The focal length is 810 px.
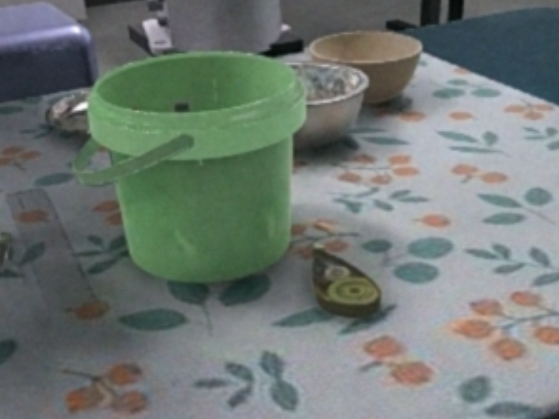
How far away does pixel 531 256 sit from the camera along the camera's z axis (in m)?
0.57

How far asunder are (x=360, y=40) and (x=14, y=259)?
1.599ft

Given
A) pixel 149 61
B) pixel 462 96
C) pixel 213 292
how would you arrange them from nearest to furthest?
1. pixel 213 292
2. pixel 149 61
3. pixel 462 96

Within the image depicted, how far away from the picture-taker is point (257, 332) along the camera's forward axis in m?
0.50

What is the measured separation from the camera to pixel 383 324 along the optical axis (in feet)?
1.64

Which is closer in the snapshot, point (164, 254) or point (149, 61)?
point (164, 254)

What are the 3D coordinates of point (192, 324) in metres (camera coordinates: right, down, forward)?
(-0.055, 0.073, 0.508)

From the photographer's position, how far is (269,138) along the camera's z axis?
51.3cm

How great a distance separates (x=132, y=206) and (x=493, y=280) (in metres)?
0.25

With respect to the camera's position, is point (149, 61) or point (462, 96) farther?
point (462, 96)

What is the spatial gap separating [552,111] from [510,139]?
94 millimetres

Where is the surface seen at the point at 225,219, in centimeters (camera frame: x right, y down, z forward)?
(-3.6, 0.7, 53.3)

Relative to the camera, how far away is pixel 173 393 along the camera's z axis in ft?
1.47

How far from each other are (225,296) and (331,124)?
0.822 feet

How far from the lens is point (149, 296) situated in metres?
0.54

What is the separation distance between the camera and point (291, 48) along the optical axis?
104.7cm

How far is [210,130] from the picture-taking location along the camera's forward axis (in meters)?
0.49
